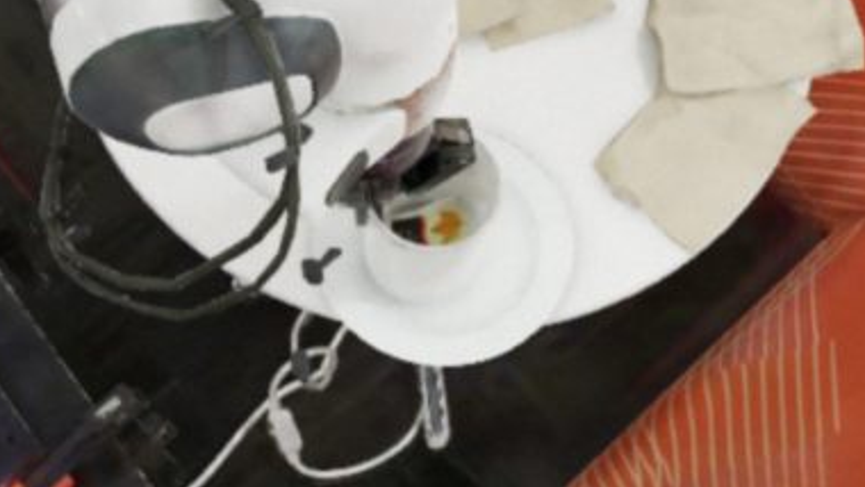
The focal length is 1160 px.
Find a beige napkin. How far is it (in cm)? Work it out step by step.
Pixel: (818, 26)
Endpoints: (656, 43), (855, 11)
Size in the image = sqrt((855 - 656)^2 + (43 - 11)^2) = 202 px
Real size ≈ 16.7 cm
Depth = focal length * real size / size in the image = 1160 * 16.7 / 202 = 95.9 cm
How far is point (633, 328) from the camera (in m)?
1.632
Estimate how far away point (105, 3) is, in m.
0.435
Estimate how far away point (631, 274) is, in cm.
86.1
